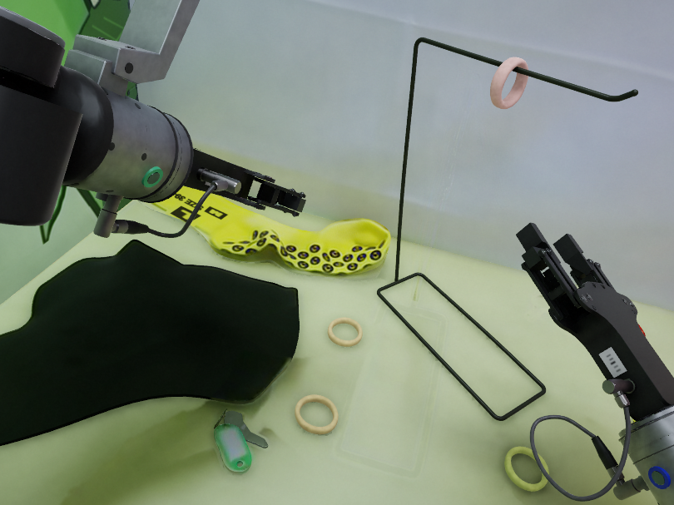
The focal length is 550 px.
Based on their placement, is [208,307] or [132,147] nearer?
[132,147]

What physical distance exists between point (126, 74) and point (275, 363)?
0.316m

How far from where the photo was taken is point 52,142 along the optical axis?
23.1 cm

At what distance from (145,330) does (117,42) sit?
0.299 meters

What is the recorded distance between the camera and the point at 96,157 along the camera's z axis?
0.875 ft

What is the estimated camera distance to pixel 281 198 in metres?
0.442

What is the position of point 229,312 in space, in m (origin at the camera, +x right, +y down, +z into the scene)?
(-0.109, 0.061, 0.553)

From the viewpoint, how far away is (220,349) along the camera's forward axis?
1.713ft

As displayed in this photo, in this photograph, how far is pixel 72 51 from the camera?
28.2 centimetres

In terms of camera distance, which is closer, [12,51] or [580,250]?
[12,51]

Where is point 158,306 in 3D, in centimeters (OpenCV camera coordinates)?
(-17.7, 5.4, 54.3)

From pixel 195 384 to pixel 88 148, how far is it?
0.292 m

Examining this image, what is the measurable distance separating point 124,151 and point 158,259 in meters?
0.326

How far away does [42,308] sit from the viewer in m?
0.545

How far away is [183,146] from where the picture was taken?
1.090 feet

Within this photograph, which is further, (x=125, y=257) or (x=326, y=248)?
(x=326, y=248)

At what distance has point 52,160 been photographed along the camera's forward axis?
0.234 metres
